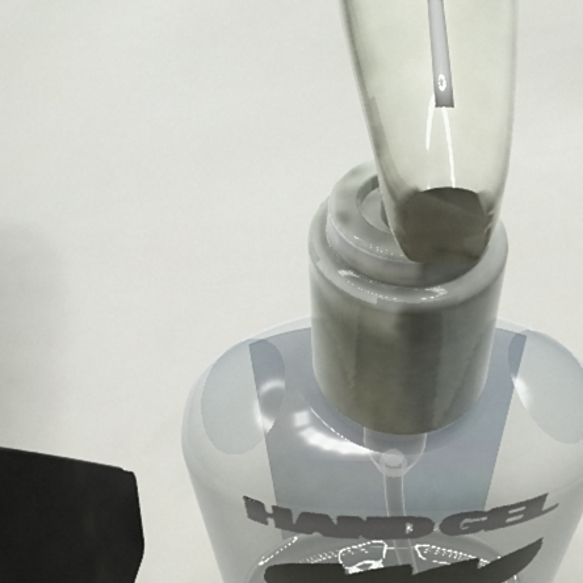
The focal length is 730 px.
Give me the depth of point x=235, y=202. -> approx. 30.7 cm
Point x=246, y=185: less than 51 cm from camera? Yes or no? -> yes
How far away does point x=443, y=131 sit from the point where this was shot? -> approx. 4.6 cm
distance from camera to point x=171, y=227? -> approx. 30.0 cm
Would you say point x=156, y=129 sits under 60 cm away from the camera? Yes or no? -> yes
